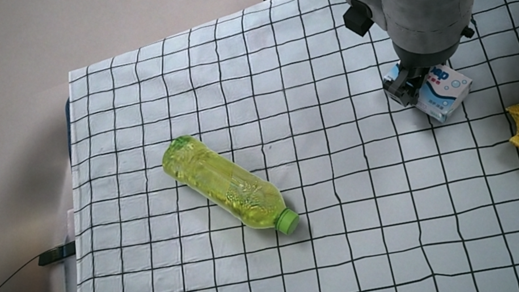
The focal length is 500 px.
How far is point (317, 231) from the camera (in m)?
0.68
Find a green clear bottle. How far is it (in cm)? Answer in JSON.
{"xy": [265, 203], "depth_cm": 65.0}
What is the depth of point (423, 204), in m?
0.66
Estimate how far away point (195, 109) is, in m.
0.79
